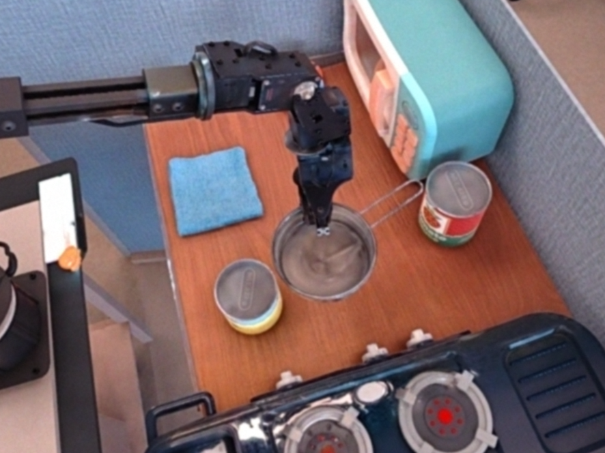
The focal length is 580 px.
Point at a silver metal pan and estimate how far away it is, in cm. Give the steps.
Pixel: (301, 247)
Opposite edges: (343, 204), (362, 285)
Apparent size = √((362 - 343)² + (285 - 204)²) = 83 px
Actual size ≈ 8.0 cm
Depth = focal length × actual size / apparent size = 580 × 8.0 / 83 = 55.9 cm
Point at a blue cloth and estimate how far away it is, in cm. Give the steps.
Pixel: (229, 183)
Opposite edges: (172, 198), (253, 182)
Apparent size = √((253 - 172)² + (198 - 182)²) = 83 px
Actual size ≈ 10.3 cm
Depth = focal length × actual size / apparent size = 580 × 10.3 / 83 = 72.0 cm
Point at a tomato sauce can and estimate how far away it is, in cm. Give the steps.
Pixel: (444, 232)
Opposite edges: (419, 212), (475, 231)
Apparent size = √((475 - 419)² + (231 - 212)²) = 59 px
Actual size ≈ 6.2 cm
Depth = focal length × actual size / apparent size = 580 × 6.2 / 59 = 60.9 cm
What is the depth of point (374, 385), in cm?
54.3
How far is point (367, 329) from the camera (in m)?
0.617
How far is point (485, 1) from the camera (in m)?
0.599
